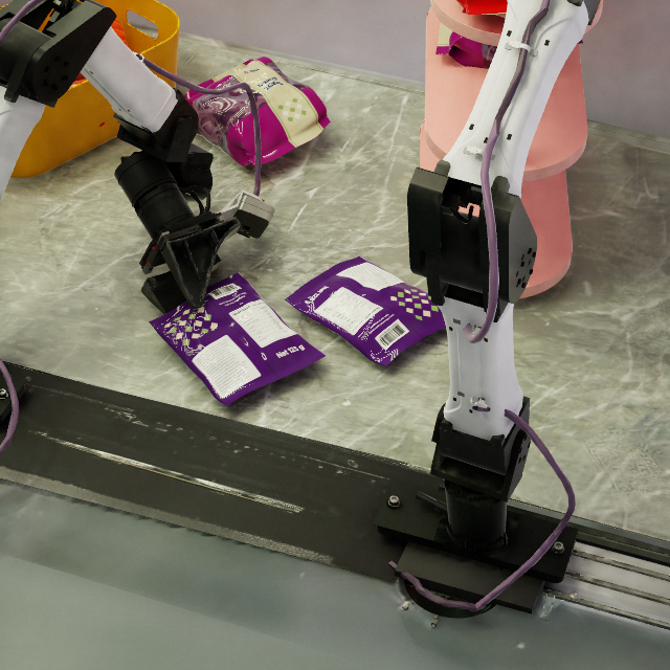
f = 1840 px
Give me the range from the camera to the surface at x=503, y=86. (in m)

1.50

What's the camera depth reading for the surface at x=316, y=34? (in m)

2.52

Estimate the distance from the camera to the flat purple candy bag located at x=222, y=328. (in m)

2.03

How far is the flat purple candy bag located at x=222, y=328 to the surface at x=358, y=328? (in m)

0.15

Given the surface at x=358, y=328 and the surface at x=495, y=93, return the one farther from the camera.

surface at x=358, y=328

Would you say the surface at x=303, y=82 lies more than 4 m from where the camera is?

no

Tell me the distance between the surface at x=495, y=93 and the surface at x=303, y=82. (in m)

1.01

